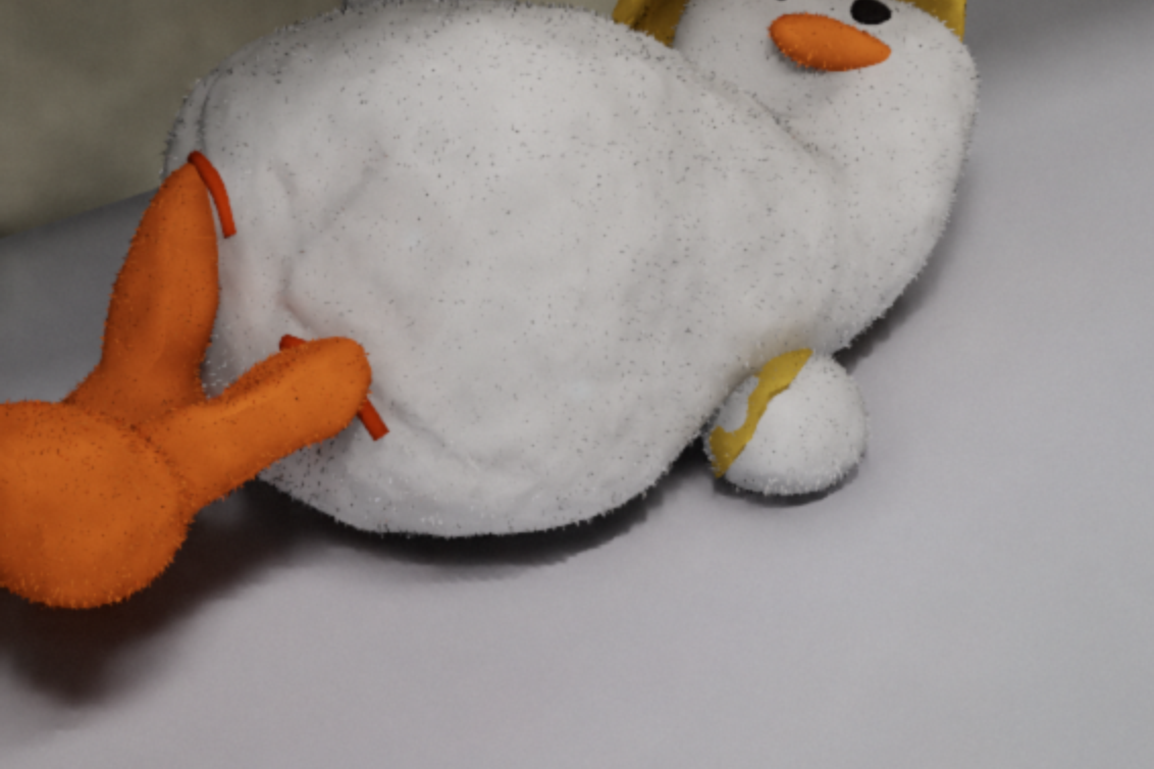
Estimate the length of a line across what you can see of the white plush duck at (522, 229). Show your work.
Physical size ~ 12.5 cm
Endpoints: (110, 296), (968, 157)
Apparent size = sqrt((968 - 110)**2 + (296 - 157)**2) = 869 px
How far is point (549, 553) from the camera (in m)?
0.705
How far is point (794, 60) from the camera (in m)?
0.738
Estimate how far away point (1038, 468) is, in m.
0.716
